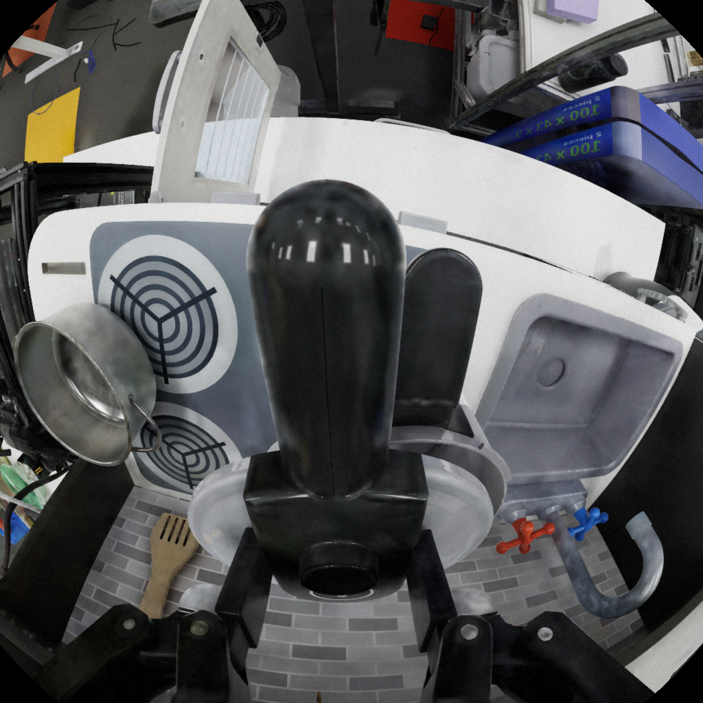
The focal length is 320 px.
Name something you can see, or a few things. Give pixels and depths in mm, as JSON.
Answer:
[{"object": "lid", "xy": [336, 502], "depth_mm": 72}, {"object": "silver pot", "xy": [86, 374], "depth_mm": 204}, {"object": "wooden spatula", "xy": [162, 563], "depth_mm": 197}]

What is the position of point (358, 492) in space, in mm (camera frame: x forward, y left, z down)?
(72, -2, 34)

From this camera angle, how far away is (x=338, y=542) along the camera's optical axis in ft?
0.256

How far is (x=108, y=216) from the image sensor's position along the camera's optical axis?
15.2cm

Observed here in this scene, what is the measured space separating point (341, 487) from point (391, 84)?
1.698 meters

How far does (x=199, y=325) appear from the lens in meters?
0.189

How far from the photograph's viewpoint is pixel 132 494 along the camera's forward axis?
26.0 centimetres

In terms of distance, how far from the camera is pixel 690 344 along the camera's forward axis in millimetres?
203

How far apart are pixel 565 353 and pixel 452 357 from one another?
10.15 inches

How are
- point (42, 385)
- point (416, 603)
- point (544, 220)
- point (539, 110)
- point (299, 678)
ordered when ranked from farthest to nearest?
point (539, 110), point (544, 220), point (42, 385), point (299, 678), point (416, 603)

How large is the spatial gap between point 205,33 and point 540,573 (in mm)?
665

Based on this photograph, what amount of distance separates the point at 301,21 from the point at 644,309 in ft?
6.042

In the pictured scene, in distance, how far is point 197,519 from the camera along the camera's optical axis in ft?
0.321

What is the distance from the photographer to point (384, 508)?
0.242 ft

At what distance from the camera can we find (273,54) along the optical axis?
1.026m

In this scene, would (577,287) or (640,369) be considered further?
(640,369)

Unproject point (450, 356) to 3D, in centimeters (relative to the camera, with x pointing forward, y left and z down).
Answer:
(11.3, -3.7, 0.2)
